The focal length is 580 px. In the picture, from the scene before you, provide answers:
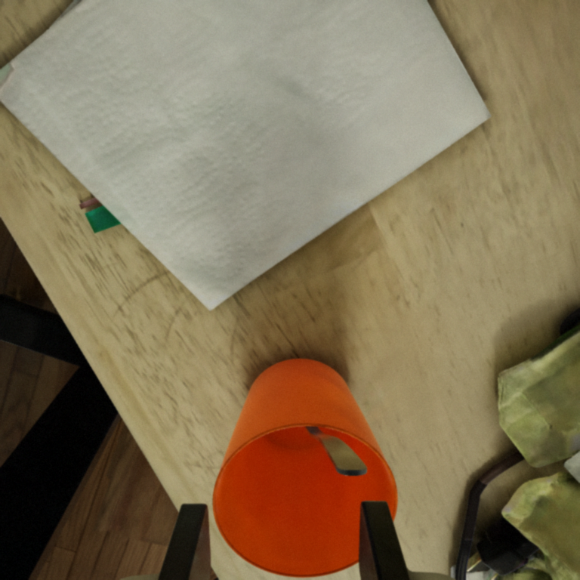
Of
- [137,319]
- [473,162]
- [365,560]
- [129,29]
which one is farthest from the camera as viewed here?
[137,319]

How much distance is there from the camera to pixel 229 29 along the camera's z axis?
25.8cm

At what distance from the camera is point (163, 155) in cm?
27.5

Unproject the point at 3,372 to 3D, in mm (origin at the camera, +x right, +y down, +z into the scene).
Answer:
(-658, 190, 1327)

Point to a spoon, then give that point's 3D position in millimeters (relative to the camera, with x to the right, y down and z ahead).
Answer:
(342, 458), at (15, 50, 170)

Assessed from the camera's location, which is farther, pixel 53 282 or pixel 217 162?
pixel 53 282

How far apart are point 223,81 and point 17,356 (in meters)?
1.23

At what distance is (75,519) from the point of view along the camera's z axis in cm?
145.7

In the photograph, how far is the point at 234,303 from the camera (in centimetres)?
30.1

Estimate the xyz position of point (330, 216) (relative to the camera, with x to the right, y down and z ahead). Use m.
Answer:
(0.020, -0.036, 0.283)

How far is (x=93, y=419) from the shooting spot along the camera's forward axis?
1037mm

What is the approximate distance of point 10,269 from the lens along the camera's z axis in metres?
1.25

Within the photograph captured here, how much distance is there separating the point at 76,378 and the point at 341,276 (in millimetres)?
968

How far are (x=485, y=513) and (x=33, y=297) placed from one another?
1.15 meters

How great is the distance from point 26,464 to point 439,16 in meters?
0.86

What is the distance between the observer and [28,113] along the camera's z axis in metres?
0.27

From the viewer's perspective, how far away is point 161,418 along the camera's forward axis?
12.64 inches

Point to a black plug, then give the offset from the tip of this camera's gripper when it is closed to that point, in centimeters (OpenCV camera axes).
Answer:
[501, 548], offset (12.1, 8.0, 16.9)

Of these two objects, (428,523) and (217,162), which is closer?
(217,162)
